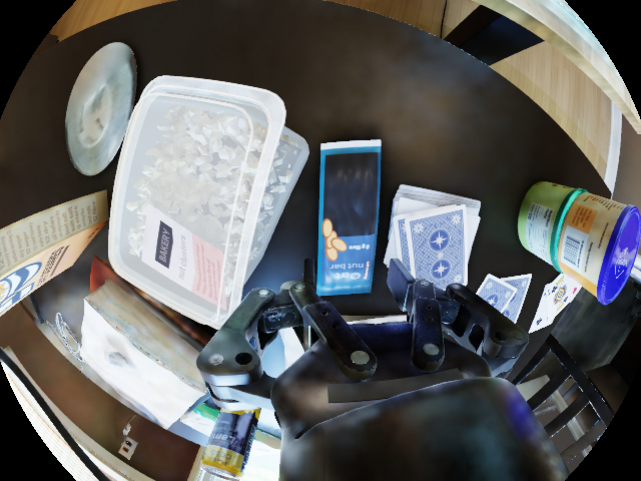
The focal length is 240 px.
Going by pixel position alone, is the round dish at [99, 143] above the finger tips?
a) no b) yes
b
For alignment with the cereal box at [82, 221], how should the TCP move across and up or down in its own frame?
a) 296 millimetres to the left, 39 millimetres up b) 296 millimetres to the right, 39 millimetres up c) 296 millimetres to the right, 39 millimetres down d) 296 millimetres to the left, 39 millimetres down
a
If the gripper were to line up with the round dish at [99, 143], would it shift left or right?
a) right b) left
b
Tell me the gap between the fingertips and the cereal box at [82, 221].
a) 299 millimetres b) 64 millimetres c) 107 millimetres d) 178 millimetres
a
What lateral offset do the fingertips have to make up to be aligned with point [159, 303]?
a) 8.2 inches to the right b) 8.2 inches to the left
b
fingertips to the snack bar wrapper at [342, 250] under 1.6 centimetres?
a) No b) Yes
a
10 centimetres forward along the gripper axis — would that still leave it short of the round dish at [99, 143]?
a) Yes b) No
b
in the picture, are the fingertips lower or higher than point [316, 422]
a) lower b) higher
b
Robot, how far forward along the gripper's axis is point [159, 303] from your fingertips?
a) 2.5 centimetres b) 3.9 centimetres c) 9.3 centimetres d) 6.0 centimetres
b
